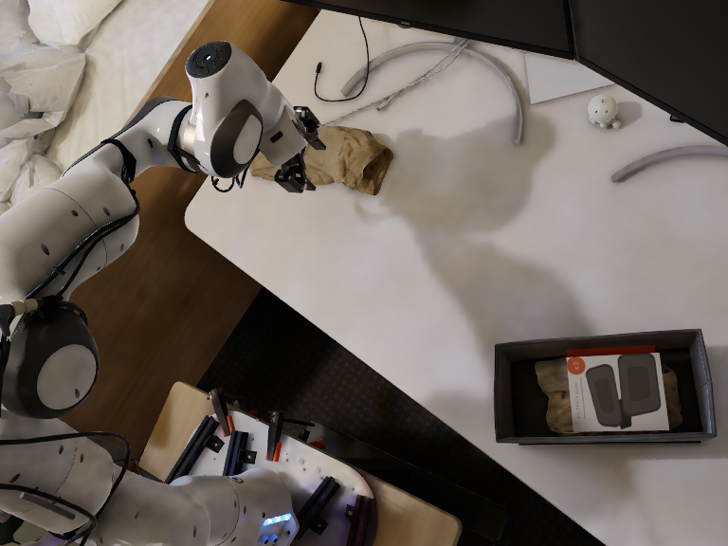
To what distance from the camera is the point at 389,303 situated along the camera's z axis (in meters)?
1.19

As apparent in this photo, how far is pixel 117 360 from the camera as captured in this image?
1.65 m

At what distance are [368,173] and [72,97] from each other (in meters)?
1.16

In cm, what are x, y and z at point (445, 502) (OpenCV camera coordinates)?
(22.3, 62.7, 172.0)

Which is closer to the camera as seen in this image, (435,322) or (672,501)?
(672,501)

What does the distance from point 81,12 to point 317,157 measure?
3.757ft

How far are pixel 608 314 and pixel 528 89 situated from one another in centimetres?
45.4

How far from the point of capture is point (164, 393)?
1859 millimetres

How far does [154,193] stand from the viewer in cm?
147.1

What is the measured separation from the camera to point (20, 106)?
5.932 feet

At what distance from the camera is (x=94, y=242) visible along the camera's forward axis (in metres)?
0.68

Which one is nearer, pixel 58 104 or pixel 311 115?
pixel 311 115

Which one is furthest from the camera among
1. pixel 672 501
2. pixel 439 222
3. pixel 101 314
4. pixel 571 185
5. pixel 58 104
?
pixel 58 104

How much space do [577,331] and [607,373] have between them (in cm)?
14.6

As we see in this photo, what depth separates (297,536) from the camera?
1136 mm

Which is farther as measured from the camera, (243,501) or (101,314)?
(101,314)

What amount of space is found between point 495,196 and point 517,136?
117mm

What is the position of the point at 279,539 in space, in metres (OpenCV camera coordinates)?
(-0.152, 0.477, 1.129)

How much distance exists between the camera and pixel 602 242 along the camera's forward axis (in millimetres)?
1065

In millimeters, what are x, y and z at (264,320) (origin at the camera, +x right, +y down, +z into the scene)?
(-351, 169, 2234)

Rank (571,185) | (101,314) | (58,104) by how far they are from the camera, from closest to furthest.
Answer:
(571,185)
(101,314)
(58,104)

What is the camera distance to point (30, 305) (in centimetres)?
61.1

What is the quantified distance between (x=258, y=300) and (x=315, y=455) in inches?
44.88
